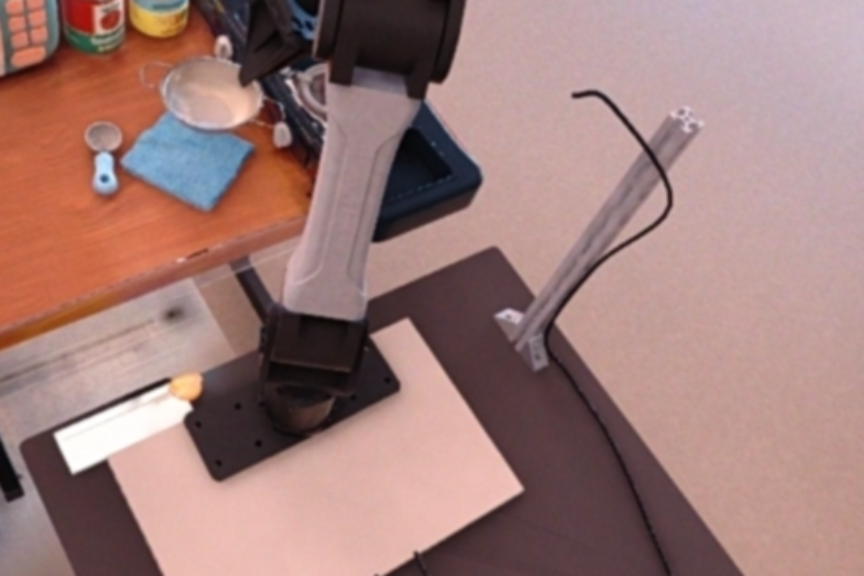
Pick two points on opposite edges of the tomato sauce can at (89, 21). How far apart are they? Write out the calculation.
Real size ≈ 6.3 cm
Opposite edges: (64, 21), (124, 21)
Size in pixels = 124 - 64 = 60 px
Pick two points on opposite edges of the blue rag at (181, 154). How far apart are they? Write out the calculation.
Real size ≈ 11.0 cm
Opposite edges: (141, 133), (232, 180)
Size in pixels = √((232 - 141)² + (180 - 133)²) = 102 px
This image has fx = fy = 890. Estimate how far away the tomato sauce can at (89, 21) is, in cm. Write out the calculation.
Depth = focal length × real size / size in pixels = 890 × 6.3 / 60 = 93.5 cm
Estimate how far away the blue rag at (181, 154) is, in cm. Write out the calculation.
Depth = focal length × real size / size in pixels = 890 × 11.0 / 102 = 96.0 cm
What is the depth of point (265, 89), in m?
0.980
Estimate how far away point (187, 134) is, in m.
0.961
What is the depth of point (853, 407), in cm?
188.3
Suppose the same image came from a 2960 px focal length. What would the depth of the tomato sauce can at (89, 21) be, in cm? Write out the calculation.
Depth = focal length × real size / size in pixels = 2960 × 6.3 / 60 = 310.8 cm
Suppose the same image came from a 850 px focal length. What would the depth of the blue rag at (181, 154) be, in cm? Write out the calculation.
Depth = focal length × real size / size in pixels = 850 × 11.0 / 102 = 91.7 cm
